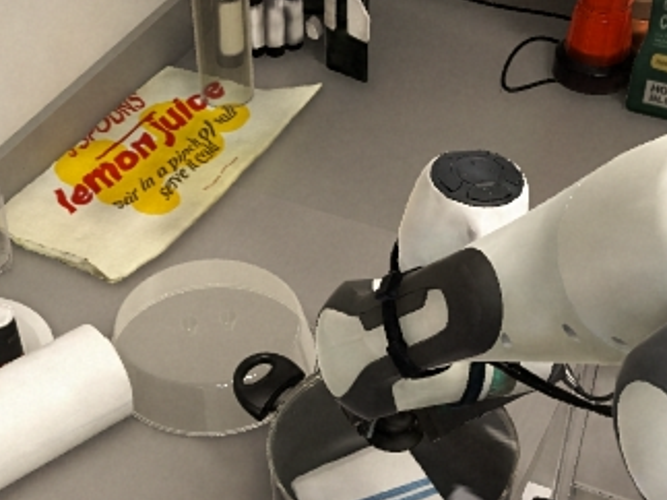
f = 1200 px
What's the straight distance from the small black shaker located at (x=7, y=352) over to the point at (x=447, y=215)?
The point at (x=447, y=215) lies at a distance from the small black shaker located at (x=7, y=352) of about 2 ft.
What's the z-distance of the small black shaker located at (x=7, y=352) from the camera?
Seen from the camera, the small black shaker located at (x=7, y=352) lies at a depth of 5 ft.
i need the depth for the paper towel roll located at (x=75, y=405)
The camera sees the paper towel roll located at (x=75, y=405) at a depth of 4 ft.
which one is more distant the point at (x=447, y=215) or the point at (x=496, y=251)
From the camera's viewpoint, the farther of the point at (x=447, y=215) and the point at (x=496, y=251) is the point at (x=447, y=215).
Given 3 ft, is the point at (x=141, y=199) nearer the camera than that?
nope
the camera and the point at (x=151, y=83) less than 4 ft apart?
nope
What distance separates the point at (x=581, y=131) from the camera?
In camera coordinates, the point at (x=581, y=131) has a depth of 6 ft.
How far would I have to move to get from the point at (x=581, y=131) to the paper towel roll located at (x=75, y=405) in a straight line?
The actual distance between the point at (x=581, y=131) and the paper towel roll located at (x=75, y=405) is close to 3 ft.
